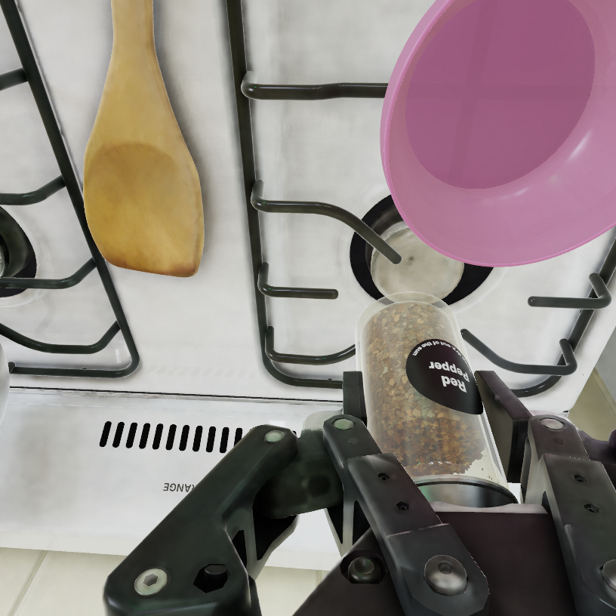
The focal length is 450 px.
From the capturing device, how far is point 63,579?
0.392m

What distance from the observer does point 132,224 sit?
0.878 ft

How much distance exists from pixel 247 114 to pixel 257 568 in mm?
212

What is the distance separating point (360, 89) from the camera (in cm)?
20.7

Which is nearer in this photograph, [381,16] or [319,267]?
[381,16]

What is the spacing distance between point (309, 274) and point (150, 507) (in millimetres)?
211

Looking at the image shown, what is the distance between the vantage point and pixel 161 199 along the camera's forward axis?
25.6cm

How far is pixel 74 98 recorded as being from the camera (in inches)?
9.45

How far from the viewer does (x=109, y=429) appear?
368 mm

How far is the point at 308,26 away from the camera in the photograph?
23.2 cm

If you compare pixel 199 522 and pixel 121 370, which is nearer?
pixel 199 522

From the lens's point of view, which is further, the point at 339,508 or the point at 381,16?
the point at 381,16

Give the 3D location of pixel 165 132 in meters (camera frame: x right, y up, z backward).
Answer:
(-0.074, 0.091, -0.232)

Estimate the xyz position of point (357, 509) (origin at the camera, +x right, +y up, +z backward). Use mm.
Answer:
(11, -43, -96)

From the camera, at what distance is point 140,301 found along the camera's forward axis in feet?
1.064

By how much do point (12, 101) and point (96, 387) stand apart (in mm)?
226

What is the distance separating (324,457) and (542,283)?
0.265m

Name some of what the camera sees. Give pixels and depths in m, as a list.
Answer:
- stove grate [254,202]: 0.244 m
- wooden spoon [151,235]: 0.271 m
- pink bowl [561,29]: 0.183 m
